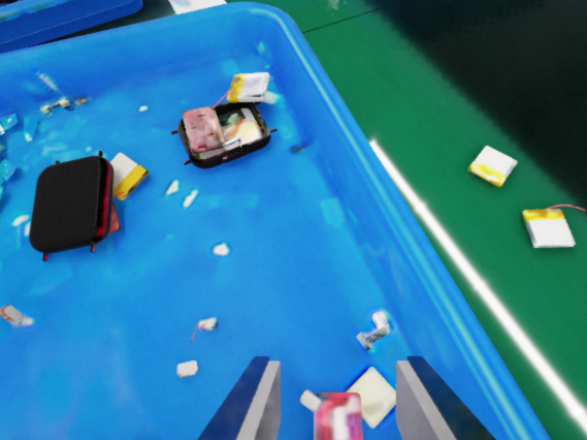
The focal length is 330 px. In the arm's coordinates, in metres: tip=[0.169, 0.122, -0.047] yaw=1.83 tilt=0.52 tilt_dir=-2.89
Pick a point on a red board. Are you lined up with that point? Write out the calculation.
Red board: at (343, 423)
Going straight down, the gripper lands at: (335, 394)
Gap right in the picture ≈ 0.003 m
Gap up in the picture ≈ -0.009 m
Picture right, in the arm's axes = (cos(yaw), sin(yaw)) = (cos(1.83), sin(1.83)) = (-0.256, 0.967)
Picture up, in the arm's axes = (-sin(yaw), cos(yaw)) = (-0.967, -0.256)
Move = gap right × picture right + gap up × picture up = 0.003 × (-0.256, 0.967) + (-0.009) × (-0.967, -0.256) = (0.008, 0.005) m
New position = tip + move = (0.169, 0.122) + (0.008, 0.005) = (0.177, 0.127) m
Length of the move = √(0.008² + 0.005²) = 0.009 m
Lined up (within 0.02 m)? 0.009 < 0.02, so yes
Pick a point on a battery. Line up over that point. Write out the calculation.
Battery: at (542, 222)
Going straight down, the gripper lands at: (335, 394)
Gap right in the picture ≈ 0.102 m
Gap up in the picture ≈ 0.075 m
Picture right, in the arm's axes = (cos(yaw), sin(yaw)) = (cos(1.83), sin(1.83)) = (-0.256, 0.967)
Picture up, in the arm's axes = (-sin(yaw), cos(yaw)) = (-0.967, -0.256)
Move = gap right × picture right + gap up × picture up = 0.102 × (-0.256, 0.967) + 0.075 × (-0.967, -0.256) = (-0.099, 0.079) m
New position = tip + move = (0.169, 0.122) + (-0.099, 0.079) = (0.070, 0.201) m
Length of the move = √((-0.099)² + 0.079²) = 0.127 m
Lined up to begin with (within 0.02 m)? 0.127 ≥ 0.02, so no
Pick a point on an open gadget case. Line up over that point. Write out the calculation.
Open gadget case: at (216, 124)
Going straight down, the gripper lands at: (335, 394)
Gap right in the picture ≈ -0.059 m
Gap up in the picture ≈ 0.127 m
Picture right, in the arm's axes = (cos(yaw), sin(yaw)) = (cos(1.83), sin(1.83)) = (-0.256, 0.967)
Picture up, in the arm's axes = (-sin(yaw), cos(yaw)) = (-0.967, -0.256)
Move = gap right × picture right + gap up × picture up = -0.059 × (-0.256, 0.967) + 0.127 × (-0.967, -0.256) = (-0.108, -0.090) m
New position = tip + move = (0.169, 0.122) + (-0.108, -0.090) = (0.061, 0.032) m
Length of the move = √((-0.108)² + (-0.090)²) = 0.141 m
Lined up to begin with (within 0.02 m)? 0.141 ≥ 0.02, so no
